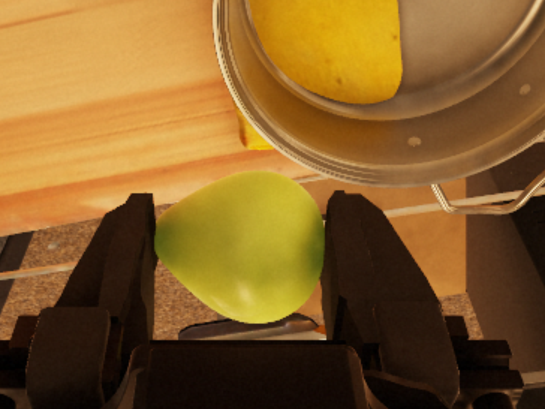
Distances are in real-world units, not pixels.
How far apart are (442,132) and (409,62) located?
2.3 cm

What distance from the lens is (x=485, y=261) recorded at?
0.673 m

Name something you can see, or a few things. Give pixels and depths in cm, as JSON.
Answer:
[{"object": "silver metal pot", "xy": [535, 48], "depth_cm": 19.1}, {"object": "green fruit", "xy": [250, 265], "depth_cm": 13.6}]

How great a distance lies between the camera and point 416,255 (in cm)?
77.4

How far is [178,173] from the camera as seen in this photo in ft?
0.754

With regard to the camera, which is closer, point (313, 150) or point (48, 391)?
point (48, 391)

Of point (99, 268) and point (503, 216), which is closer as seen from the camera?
point (99, 268)

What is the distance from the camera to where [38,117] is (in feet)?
0.696

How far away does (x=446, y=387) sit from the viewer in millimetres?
111

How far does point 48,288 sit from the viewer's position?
3.383 feet

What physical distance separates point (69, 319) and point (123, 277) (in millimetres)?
14

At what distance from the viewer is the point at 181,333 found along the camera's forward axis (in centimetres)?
31.6

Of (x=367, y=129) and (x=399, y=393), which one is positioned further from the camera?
(x=367, y=129)

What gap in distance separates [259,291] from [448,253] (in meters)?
0.669

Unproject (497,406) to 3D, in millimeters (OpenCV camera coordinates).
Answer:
(39, 35, 119)

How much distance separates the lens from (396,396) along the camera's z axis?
10.7cm

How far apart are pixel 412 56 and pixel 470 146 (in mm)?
31

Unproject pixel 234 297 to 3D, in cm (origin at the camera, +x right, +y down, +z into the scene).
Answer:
(-0.8, 1.9, 14.0)
